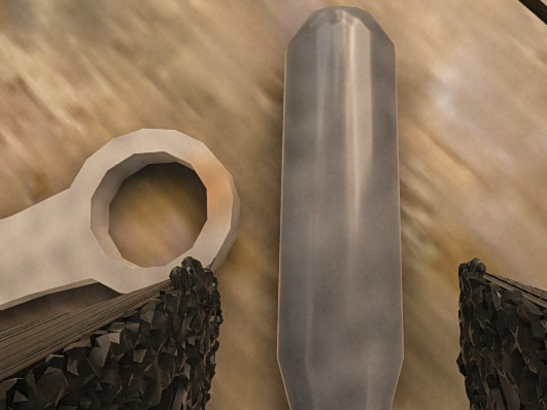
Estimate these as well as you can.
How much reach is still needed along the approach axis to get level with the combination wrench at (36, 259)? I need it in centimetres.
0.9 centimetres
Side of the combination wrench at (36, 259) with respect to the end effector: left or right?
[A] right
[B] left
[B] left
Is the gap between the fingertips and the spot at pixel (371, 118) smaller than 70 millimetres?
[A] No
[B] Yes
[B] Yes
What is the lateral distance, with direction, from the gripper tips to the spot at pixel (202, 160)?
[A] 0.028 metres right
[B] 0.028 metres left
[B] 0.028 metres left
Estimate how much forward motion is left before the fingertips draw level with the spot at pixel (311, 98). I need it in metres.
0.012 metres
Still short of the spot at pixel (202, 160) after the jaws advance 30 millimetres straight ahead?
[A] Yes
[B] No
[B] No
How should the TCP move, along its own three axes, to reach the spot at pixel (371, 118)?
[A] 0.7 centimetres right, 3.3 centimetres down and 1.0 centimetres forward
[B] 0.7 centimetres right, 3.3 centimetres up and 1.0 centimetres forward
[B] 0.7 centimetres right, 3.3 centimetres up and 1.0 centimetres forward
